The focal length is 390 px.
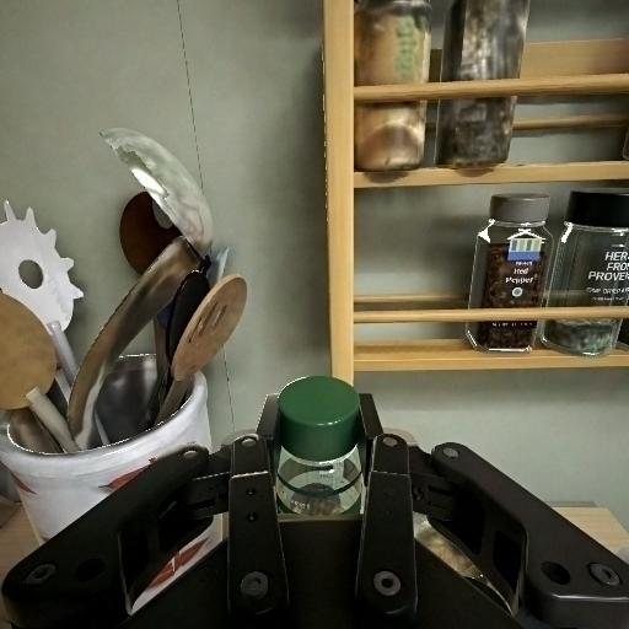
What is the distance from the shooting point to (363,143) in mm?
228

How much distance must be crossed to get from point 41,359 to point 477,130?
30.4cm

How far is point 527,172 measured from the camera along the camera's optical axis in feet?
0.767

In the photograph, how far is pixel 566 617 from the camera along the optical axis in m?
0.079

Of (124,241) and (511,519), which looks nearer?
(511,519)

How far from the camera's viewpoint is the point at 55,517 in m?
0.251

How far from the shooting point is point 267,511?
95mm

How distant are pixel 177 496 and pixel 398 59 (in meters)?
0.229

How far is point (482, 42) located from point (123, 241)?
279 mm

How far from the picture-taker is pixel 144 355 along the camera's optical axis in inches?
14.15

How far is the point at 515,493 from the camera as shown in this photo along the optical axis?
0.351ft

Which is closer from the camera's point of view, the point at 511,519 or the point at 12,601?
the point at 12,601

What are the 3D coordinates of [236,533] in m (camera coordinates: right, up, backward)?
(-0.018, -0.050, -0.089)

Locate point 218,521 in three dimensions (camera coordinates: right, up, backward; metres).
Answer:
(-0.084, -0.181, -0.340)

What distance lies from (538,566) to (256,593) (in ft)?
0.200

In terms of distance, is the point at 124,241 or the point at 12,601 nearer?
the point at 12,601

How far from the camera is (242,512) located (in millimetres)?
95
